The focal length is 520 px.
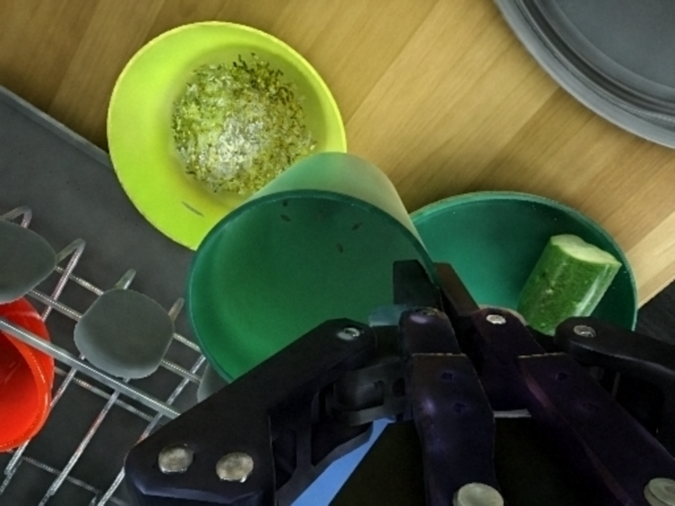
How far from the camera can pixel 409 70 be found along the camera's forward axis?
285 millimetres

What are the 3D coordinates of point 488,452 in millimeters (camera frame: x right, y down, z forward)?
(22, 30, 77)

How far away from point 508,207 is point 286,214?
15.3 cm

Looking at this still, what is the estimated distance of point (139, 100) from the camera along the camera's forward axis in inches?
10.64

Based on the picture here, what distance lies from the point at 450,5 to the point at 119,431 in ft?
1.153

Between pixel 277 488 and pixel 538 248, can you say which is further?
pixel 538 248

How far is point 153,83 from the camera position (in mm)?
273

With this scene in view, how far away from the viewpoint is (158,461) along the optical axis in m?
0.079

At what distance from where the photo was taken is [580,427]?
0.267ft

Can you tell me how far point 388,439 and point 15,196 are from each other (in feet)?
0.984

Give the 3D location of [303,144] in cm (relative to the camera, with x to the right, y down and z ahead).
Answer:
(-1.9, -6.3, 30.2)

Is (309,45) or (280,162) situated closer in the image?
(309,45)

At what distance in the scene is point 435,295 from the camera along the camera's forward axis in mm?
138

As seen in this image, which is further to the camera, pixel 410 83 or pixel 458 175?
pixel 458 175

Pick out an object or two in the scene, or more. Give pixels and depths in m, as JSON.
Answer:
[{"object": "yellow-green bowl", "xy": [150, 162], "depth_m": 0.290}, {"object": "grey dish rack", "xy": [124, 319], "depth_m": 0.238}]

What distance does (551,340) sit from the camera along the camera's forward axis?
0.125 metres

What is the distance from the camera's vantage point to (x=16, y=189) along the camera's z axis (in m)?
0.304
